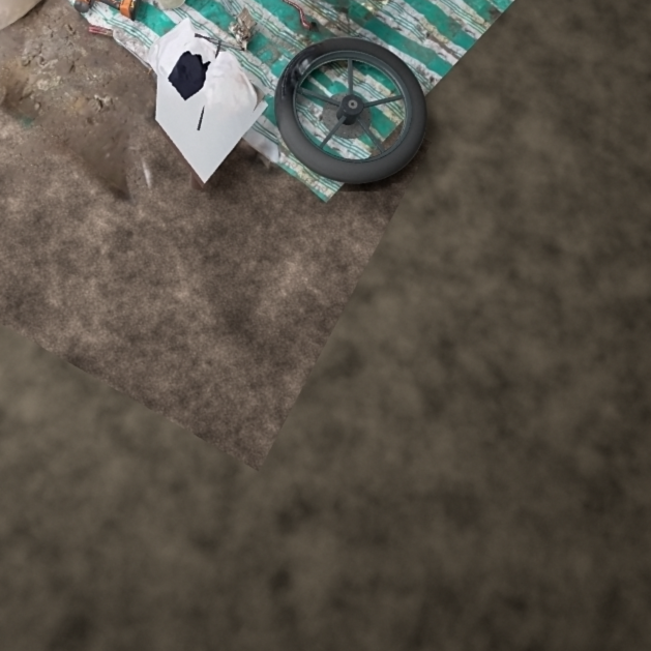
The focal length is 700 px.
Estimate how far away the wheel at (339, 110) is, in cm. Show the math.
True size ≈ 53.7 cm
Edges: (274, 110), (427, 110)
Size in pixels = 427 - 274 = 153 px
Depth = focal length * true size / size in pixels = 700 * 53.7 / 153 = 245.7 cm
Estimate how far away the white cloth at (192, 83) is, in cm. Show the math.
True size ≈ 44.4 cm
Edges: (158, 38), (237, 142)
Size in pixels = sqrt((237 - 158)^2 + (142 - 38)^2) = 131 px
Depth = focal length * true size / size in pixels = 700 * 44.4 / 131 = 237.3 cm
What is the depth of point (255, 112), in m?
2.302
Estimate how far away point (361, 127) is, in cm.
249.9
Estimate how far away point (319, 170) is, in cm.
237.5
